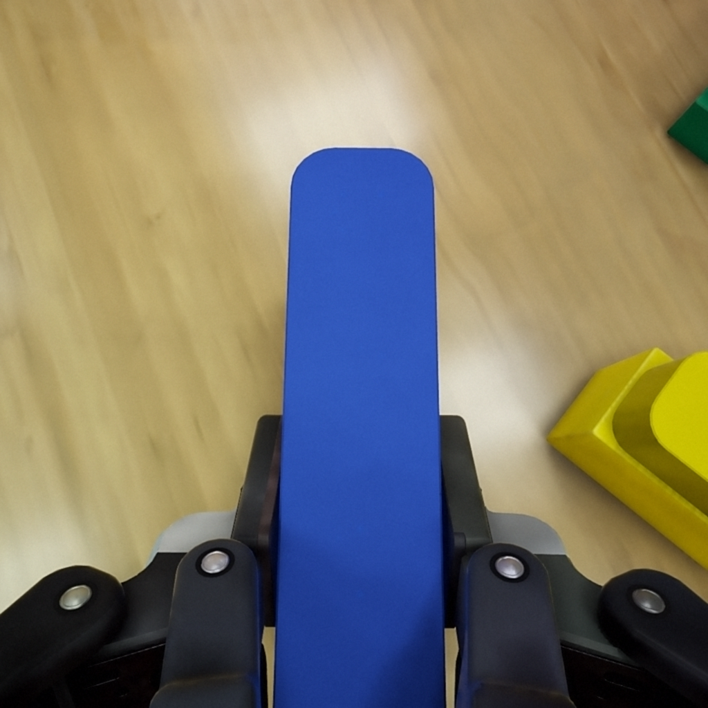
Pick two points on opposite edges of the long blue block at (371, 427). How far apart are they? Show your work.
Real size ~ 2.8 cm
Edge pixels: (282, 427), (439, 427)
Size in the image = 439 - 282 = 157 px
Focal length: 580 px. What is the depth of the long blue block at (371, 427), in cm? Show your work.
Depth = focal length * real size / size in the image = 580 * 2.8 / 157 = 10.3 cm
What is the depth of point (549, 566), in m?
0.092
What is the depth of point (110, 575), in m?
0.084
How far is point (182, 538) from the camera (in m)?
0.097
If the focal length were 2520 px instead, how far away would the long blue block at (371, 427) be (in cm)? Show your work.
Depth = focal length * real size / size in the image = 2520 * 2.8 / 157 = 44.9 cm
